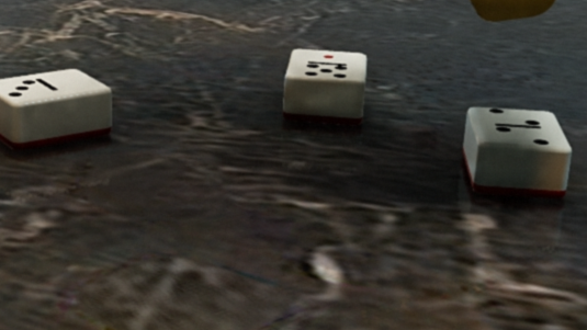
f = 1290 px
Estimate the extra distance from the camera to the spot at pixel (167, 20) compared with the spot at pixel (329, 269).
Answer: ~18.3 cm.
If I'm looking through this camera, how far away is the spot at pixel (235, 167)?
Answer: ~32.4 cm.
How far is the spot at pixel (79, 23) from where the picture was taken?
Answer: ~44.5 cm.
distance from camera to the spot at pixel (507, 9)?
Answer: ~29.2 cm.
Is the gap between the camera and the spot at pixel (326, 223) smaller than 64 cm?
Answer: Yes.
what is distance of the spot at pixel (209, 191) to the camera
Answer: ~30.8 cm.
